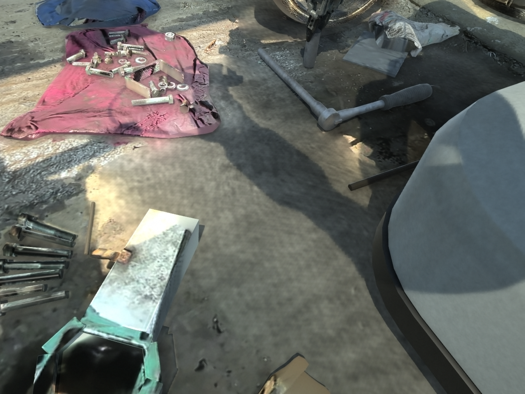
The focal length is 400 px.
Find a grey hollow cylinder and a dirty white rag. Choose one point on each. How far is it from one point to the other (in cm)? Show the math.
Grey hollow cylinder: at (313, 45), depth: about 84.0 cm
Dirty white rag: at (411, 40), depth: about 94.5 cm
Gap across the image: about 24.7 cm
Depth gap = 94.5 - 84.0 = 10.5 cm
Distance = sqrt(gap across the image^2 + depth gap^2) = sqrt(24.7^2 + 10.5^2) = 26.8 cm
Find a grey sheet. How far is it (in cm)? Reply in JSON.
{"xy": [362, 56], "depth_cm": 93.1}
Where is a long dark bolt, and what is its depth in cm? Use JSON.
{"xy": [10, 249], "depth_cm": 50.2}
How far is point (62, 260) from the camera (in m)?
0.508
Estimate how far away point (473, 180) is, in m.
0.349
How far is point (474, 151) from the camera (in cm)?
36.9
